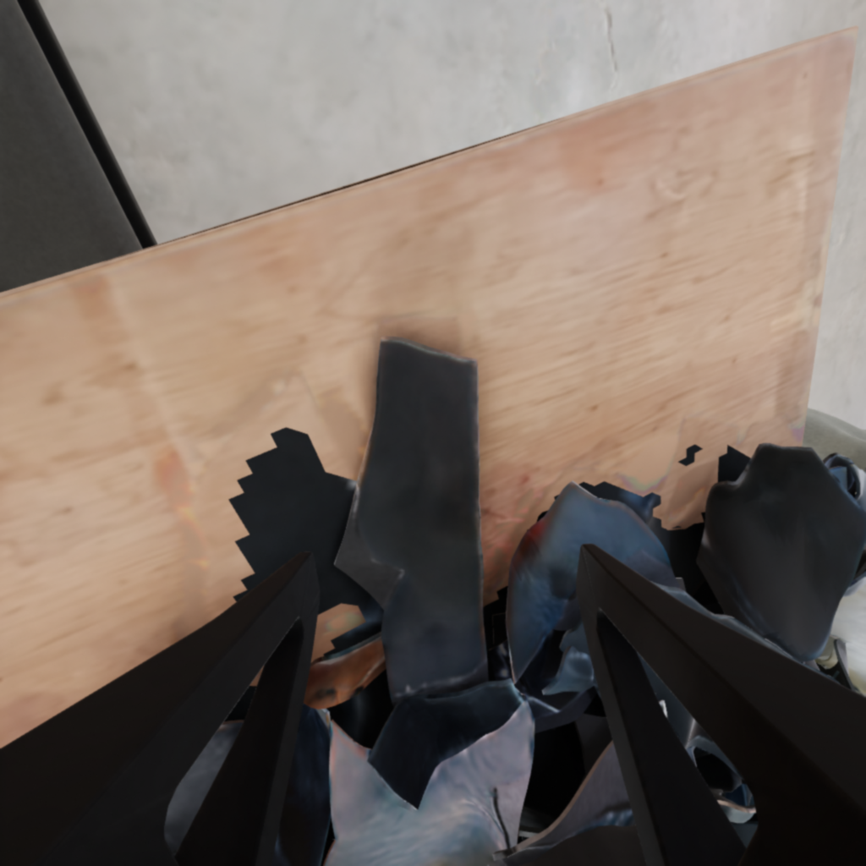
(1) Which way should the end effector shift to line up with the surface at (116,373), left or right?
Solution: Left.
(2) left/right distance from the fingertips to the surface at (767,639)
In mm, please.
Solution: Right: 106 mm.
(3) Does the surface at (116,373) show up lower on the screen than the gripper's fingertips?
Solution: No.
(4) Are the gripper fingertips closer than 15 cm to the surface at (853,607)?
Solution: No.
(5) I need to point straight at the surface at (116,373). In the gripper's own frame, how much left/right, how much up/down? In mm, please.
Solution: Left: 69 mm / up: 47 mm.
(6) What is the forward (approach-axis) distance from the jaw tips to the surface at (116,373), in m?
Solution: 0.007 m.
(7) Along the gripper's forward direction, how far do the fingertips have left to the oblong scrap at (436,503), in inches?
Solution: 0.9 in.
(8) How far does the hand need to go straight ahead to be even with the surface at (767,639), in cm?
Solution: 2.2 cm.
